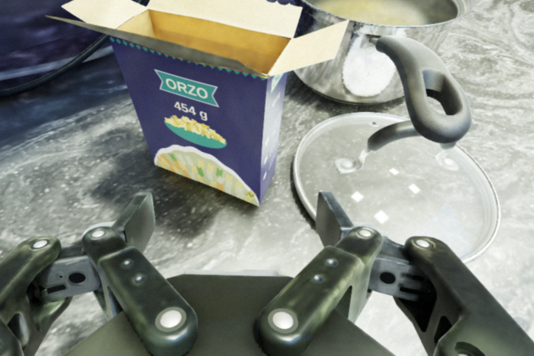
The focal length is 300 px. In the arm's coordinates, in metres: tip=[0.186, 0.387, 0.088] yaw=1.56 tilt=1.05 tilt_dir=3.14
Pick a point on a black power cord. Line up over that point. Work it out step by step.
Black power cord: pixel (80, 58)
Where the gripper would land: (236, 251)
Error right in the picture ≈ -0.199 m
Error up in the picture ≈ 0.247 m
Picture right, in the arm's axes = (cos(yaw), sin(yaw)) = (cos(1.56), sin(1.56)) = (0.011, 1.000)
Picture up, in the arm's axes = (-sin(yaw), cos(yaw)) = (-1.000, 0.011)
Move = error right · picture right + error up · picture up = -0.199 · (0.011, 1.000) + 0.247 · (-1.000, 0.011) = (-0.249, -0.196) m
Target = tip + move = (0.186, 0.387) + (-0.249, -0.196) = (-0.063, 0.191) m
Distance to move = √((-0.249)² + (-0.196)²) = 0.317 m
Lined up before the move (within 0.02 m)? 0.317 ≥ 0.02, so no
